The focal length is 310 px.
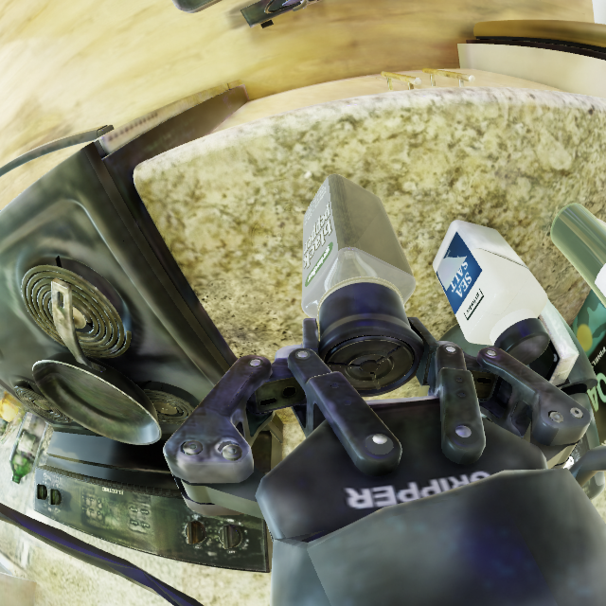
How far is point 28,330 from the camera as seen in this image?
39.3cm

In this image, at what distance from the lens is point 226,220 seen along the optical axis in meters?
0.326

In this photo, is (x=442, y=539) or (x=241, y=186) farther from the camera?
(x=241, y=186)

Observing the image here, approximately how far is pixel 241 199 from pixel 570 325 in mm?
650

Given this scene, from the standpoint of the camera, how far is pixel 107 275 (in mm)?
317

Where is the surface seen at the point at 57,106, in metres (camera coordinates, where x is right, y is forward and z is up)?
(-1.069, 0.853, 0.855)

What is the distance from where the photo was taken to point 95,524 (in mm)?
485

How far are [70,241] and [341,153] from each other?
0.314 m

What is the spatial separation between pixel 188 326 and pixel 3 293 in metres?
0.340

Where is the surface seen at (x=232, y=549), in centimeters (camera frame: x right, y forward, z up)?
(-12.8, 43.0, -44.9)

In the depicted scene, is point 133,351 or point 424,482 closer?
point 424,482

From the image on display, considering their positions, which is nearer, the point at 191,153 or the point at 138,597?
the point at 191,153

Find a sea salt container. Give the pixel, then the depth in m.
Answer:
[494,272], 0.251 m

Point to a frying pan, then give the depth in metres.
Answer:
[95,403], 0.524 metres

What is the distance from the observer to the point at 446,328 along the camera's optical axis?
0.458 meters

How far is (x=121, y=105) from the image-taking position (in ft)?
3.018

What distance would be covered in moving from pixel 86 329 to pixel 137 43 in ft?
3.605

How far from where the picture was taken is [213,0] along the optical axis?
0.758 feet

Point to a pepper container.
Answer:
(343,293)

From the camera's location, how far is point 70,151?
1.013 meters
